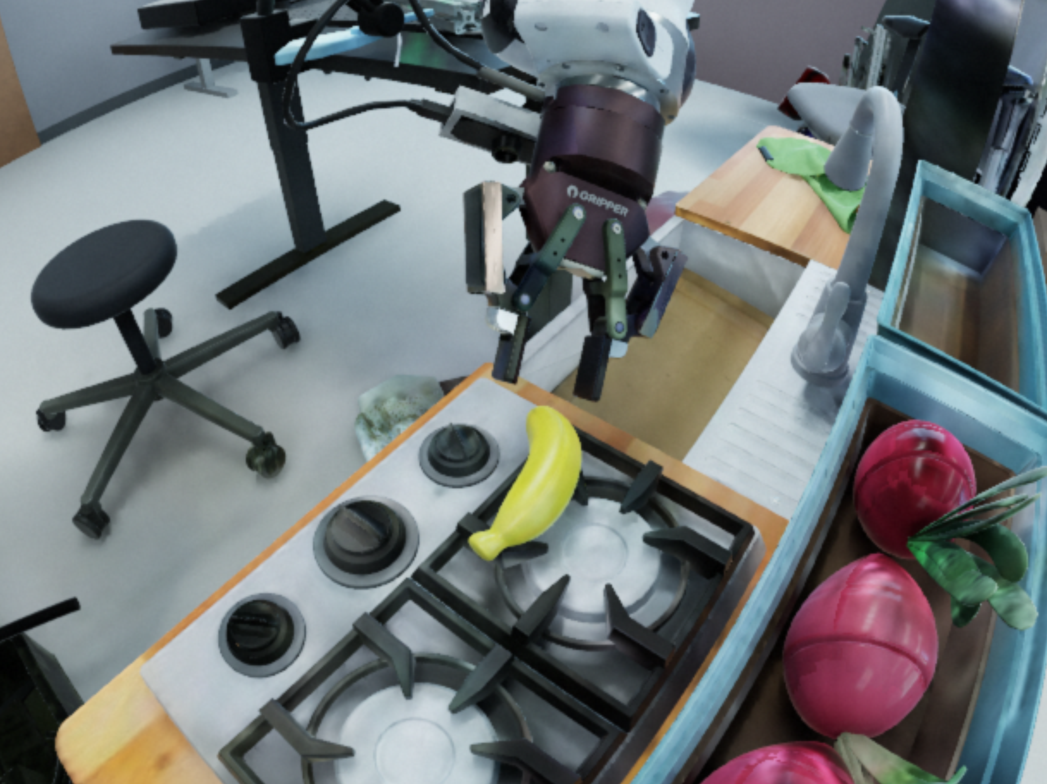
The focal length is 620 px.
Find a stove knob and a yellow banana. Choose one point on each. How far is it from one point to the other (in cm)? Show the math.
Stove knob: at (361, 525), depth ≈ 31.9 cm
Yellow banana: at (542, 489), depth ≈ 29.7 cm
Offset in the image plane ≈ 9.6 cm
Depth offset = 31.9 - 29.7 = 2.2 cm
Total distance = √(offset in the image plane² + depth offset²) = √(9.6² + 2.2²) = 9.8 cm
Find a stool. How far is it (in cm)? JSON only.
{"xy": [107, 274], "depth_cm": 90.7}
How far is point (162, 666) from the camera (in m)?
0.280
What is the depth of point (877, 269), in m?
0.498
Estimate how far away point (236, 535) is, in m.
1.020
